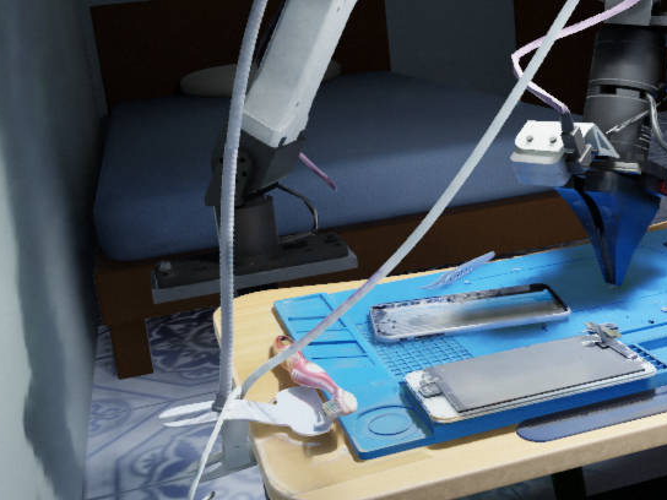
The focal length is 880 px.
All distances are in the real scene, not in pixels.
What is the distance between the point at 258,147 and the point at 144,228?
95.4 centimetres

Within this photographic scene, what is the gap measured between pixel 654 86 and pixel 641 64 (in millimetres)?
22

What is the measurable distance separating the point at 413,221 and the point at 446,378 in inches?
50.75

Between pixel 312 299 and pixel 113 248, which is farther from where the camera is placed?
pixel 113 248

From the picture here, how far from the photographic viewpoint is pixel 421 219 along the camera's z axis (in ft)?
6.126

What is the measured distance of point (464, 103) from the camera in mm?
2492

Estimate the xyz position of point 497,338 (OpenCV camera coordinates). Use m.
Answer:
(0.126, 0.068, 0.676)

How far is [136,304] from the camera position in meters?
1.778

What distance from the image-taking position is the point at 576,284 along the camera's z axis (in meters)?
0.768

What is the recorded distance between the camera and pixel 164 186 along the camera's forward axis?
1787mm

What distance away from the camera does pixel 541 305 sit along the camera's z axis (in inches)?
28.56

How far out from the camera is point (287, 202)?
1.812 metres

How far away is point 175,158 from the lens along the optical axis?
210.1 centimetres

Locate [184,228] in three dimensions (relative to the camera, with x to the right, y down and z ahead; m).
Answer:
(-0.296, -0.043, 1.780)

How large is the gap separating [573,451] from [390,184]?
1355 millimetres

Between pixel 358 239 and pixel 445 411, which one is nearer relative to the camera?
pixel 445 411

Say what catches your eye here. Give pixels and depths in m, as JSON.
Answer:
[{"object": "gooseneck lamp", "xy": [228, 158], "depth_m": 0.534}, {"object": "silver phone housing", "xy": [383, 316], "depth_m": 0.739}, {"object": "phone screen assembly", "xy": [437, 391], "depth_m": 0.568}]

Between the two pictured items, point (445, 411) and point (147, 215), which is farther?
point (147, 215)
